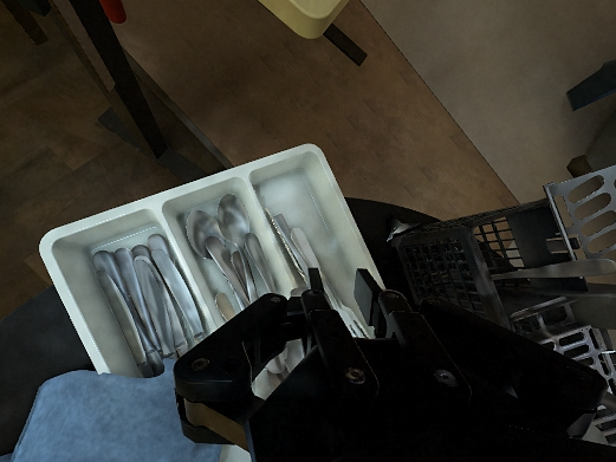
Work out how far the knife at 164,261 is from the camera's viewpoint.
25.2 centimeters
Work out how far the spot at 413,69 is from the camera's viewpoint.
147.4 centimeters
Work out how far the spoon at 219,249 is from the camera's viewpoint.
27.2 centimeters
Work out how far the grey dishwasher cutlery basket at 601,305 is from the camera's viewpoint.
23.0 centimeters
